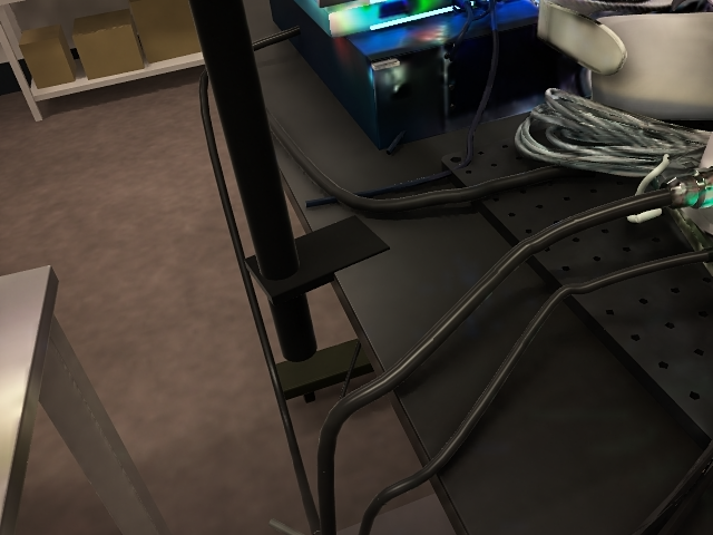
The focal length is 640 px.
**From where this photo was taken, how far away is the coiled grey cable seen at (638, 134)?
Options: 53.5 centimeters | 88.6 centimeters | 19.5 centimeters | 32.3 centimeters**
53.5 centimeters

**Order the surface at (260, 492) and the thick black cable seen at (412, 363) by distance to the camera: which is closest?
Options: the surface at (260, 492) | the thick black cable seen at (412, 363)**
the thick black cable seen at (412, 363)

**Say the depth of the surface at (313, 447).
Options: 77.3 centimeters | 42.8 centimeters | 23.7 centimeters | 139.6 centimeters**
139.6 centimeters

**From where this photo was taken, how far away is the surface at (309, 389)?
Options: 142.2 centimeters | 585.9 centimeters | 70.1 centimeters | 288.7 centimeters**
142.2 centimeters

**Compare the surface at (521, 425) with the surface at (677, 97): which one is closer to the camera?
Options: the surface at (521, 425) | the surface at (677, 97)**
the surface at (521, 425)

